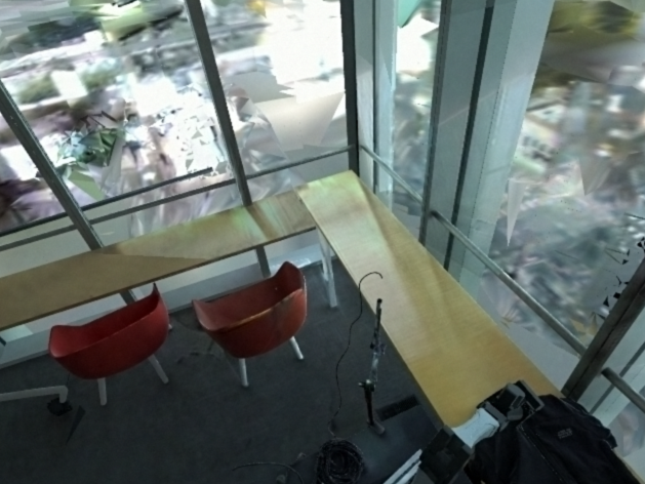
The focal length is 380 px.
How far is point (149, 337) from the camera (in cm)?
202.1
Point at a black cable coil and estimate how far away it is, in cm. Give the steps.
Pixel: (352, 453)
Opposite edges: (317, 454), (361, 476)
Apparent size = √((361 - 317)² + (476 - 454)²) = 49 px
Actual size ≈ 15.6 cm
Distance from the camera = focal length · actual size / apparent size = 380 · 15.6 / 49 = 121.0 cm
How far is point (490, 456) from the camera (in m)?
1.264
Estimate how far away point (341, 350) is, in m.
2.517
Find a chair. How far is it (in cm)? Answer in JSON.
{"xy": [118, 346], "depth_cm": 190.4}
